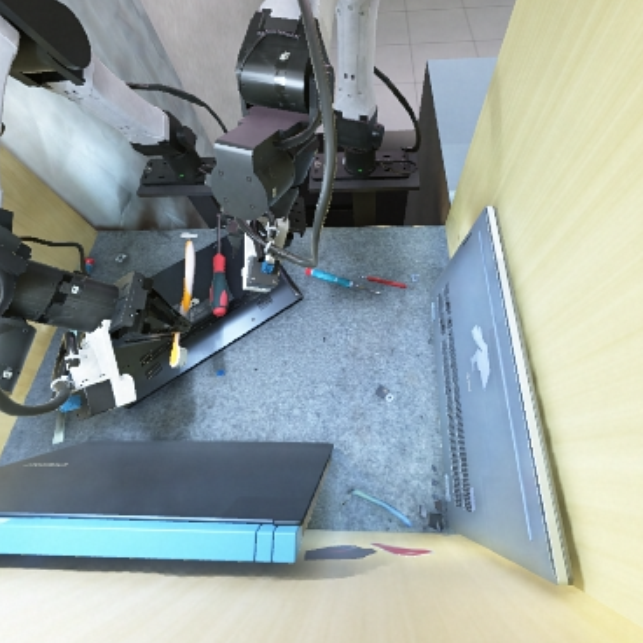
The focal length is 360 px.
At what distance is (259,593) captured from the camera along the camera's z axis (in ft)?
0.912

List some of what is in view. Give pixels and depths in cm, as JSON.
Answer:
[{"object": "leaning silver laptop", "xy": [481, 374], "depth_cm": 37.6}, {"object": "black laptop", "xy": [203, 486], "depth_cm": 37.4}]

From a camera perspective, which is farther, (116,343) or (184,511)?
(116,343)

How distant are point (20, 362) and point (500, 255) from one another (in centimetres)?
46.1

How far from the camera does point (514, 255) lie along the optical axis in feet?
1.072

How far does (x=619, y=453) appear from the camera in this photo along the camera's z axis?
0.214m

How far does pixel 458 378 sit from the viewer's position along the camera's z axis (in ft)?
1.452

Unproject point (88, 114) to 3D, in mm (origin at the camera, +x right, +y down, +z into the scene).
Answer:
(-453, -436, 660)

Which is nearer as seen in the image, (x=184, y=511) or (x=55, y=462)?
(x=184, y=511)

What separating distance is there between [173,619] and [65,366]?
27.6cm

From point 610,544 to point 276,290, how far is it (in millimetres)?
480

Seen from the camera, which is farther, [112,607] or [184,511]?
[184,511]

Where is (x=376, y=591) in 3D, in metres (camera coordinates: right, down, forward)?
(0.042, 0.165, 0.279)

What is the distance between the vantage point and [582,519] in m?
0.264

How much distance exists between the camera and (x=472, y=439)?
0.402m

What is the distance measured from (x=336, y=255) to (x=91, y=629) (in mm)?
511

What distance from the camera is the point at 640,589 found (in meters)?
0.214

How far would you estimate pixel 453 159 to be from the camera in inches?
24.54
